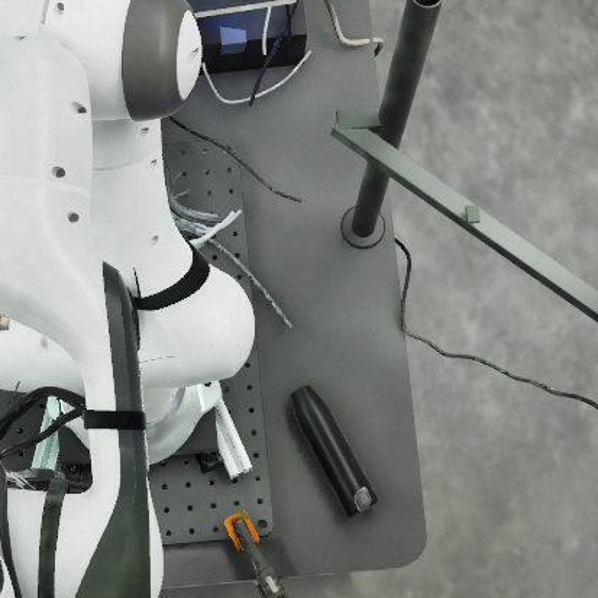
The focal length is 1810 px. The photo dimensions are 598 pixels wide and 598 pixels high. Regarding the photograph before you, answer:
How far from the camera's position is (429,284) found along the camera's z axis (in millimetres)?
2936

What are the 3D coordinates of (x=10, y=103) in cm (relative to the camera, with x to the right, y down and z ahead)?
(-20.0, -13.6, 125.0)

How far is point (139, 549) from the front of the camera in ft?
4.068

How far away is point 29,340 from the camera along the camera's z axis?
157.2 cm

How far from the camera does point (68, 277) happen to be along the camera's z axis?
4.106 ft

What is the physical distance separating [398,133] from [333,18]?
43.0cm

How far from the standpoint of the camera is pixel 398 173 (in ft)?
5.426

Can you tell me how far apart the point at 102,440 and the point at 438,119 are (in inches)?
72.34

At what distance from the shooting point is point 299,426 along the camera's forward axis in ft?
6.573

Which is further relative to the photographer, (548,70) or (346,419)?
(548,70)

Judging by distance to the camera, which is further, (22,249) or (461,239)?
(461,239)

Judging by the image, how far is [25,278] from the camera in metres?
1.245

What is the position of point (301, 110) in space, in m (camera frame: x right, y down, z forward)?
(0.003, -0.218, 2.092)

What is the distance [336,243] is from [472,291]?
0.913 meters

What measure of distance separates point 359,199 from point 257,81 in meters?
0.193

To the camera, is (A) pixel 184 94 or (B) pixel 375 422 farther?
(B) pixel 375 422

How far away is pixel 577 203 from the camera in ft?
9.766
